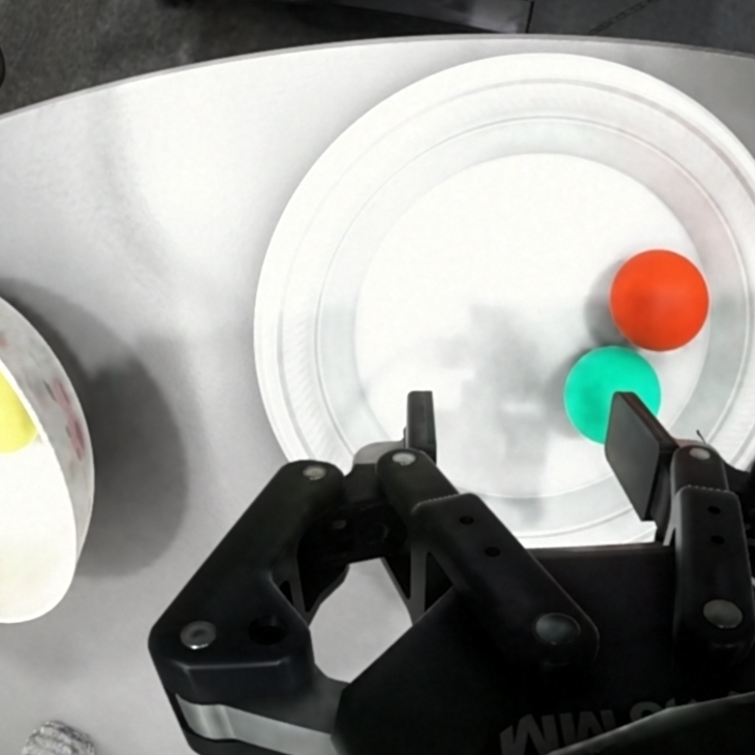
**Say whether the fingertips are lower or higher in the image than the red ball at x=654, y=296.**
Lower

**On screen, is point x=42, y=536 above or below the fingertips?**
Below

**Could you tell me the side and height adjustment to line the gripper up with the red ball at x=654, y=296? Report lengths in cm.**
Right: 5.4 centimeters / up: 2.9 centimeters

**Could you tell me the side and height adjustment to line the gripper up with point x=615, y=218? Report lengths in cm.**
Right: 4.9 centimeters / up: 5.2 centimeters

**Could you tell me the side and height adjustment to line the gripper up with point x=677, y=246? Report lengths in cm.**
Right: 7.8 centimeters / up: 4.3 centimeters

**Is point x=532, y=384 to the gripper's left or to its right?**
Right

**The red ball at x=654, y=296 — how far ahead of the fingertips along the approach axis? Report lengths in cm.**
3.8 centimeters

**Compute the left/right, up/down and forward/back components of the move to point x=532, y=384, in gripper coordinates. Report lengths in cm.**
Right: 2.0 centimeters / down: 2.1 centimeters / forward: 7.5 centimeters

